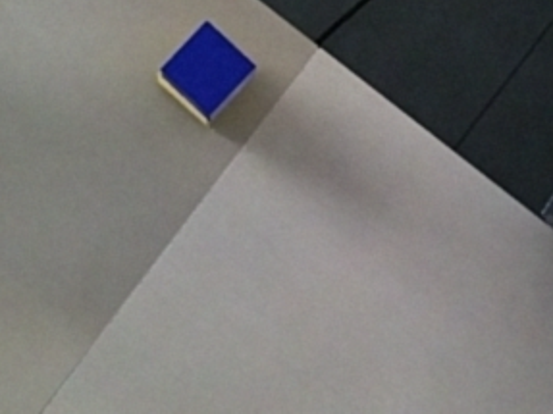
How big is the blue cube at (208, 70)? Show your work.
Physical span ≈ 6.5 cm
Endpoints: (183, 97), (233, 44)
Span in the image = √((233 − 183)² + (97 − 44)²) = 73 px
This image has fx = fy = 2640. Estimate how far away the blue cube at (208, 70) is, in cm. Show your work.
Distance = focal length × physical span / span in the image = 2640 × 6.5 / 73 = 235.1 cm
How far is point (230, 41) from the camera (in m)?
2.437
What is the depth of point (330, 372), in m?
2.390
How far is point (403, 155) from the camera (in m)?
2.427
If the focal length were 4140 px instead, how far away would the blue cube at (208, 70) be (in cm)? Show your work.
Distance = focal length × physical span / span in the image = 4140 × 6.5 / 73 = 368.6 cm
